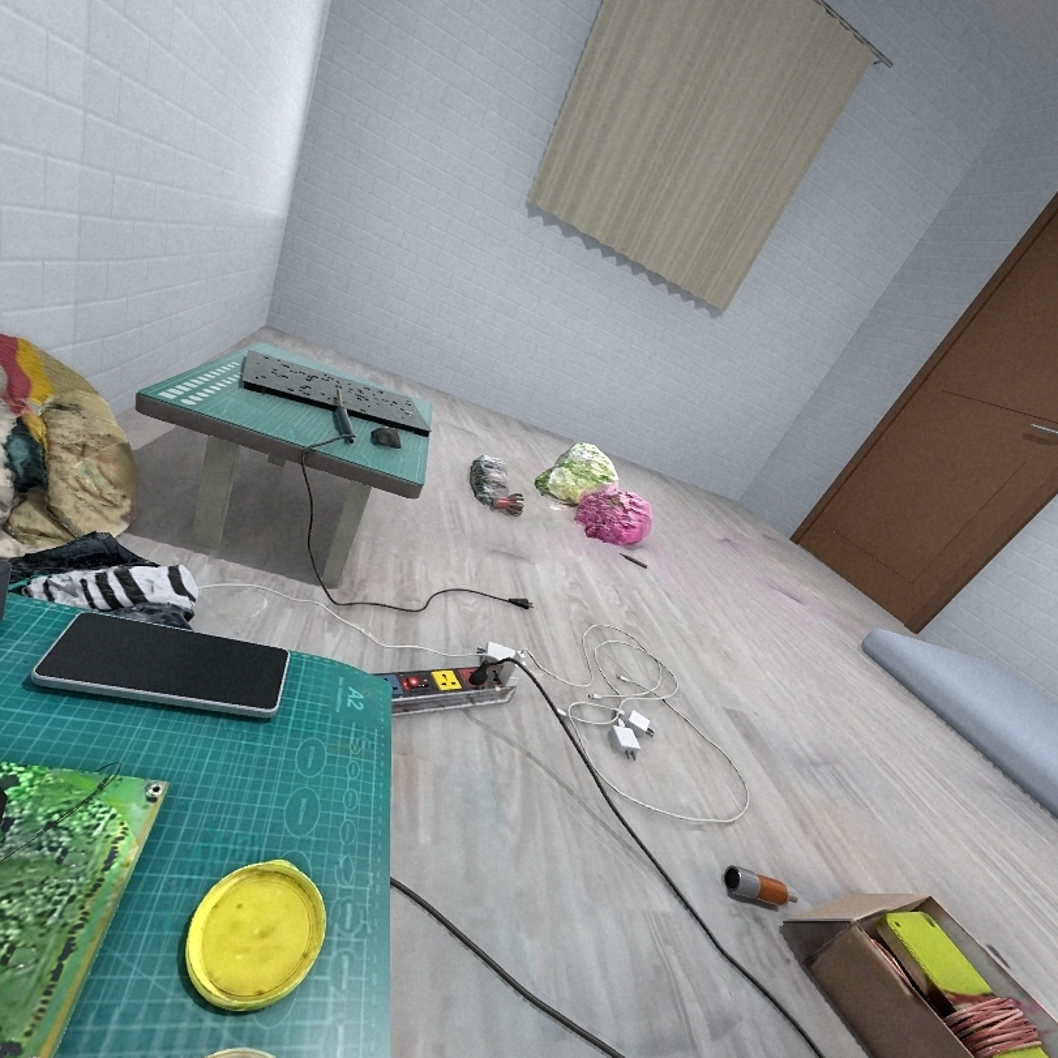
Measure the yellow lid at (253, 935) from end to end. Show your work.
Physical size ~ 7.2 cm
Opposite edges: (209, 891), (300, 982)
Size in pixels = sqrt((300 - 209)**2 + (982 - 891)**2) = 129 px
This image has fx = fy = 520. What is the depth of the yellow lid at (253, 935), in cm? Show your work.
Distance from the camera = focal length * physical size / size in pixels = 520 * 7.2 / 129 = 29.0 cm
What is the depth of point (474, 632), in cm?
107.1
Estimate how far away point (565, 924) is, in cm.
62.3
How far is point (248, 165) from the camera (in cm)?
171.2
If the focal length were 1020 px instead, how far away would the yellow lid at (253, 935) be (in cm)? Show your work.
Distance from the camera = focal length * physical size / size in pixels = 1020 * 7.2 / 129 = 56.9 cm
